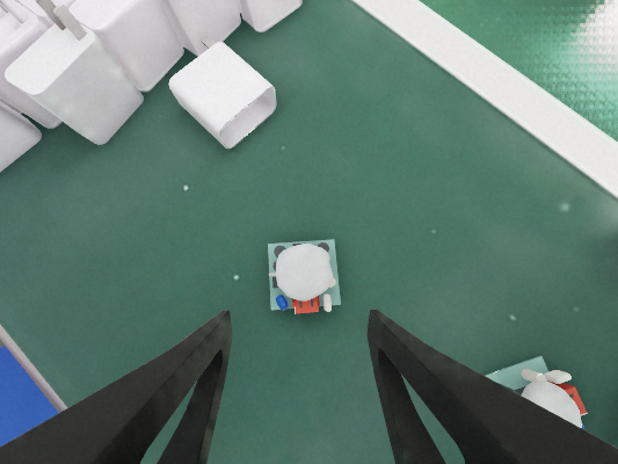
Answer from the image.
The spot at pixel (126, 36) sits 0.17 meters from the camera.
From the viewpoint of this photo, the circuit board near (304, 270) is 0.16 meters away.
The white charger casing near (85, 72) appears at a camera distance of 0.16 meters.
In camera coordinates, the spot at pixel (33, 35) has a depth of 0.15 meters.
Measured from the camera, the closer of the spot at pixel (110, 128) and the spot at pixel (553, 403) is the spot at pixel (553, 403).
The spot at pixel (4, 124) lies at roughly 0.17 meters from the camera.
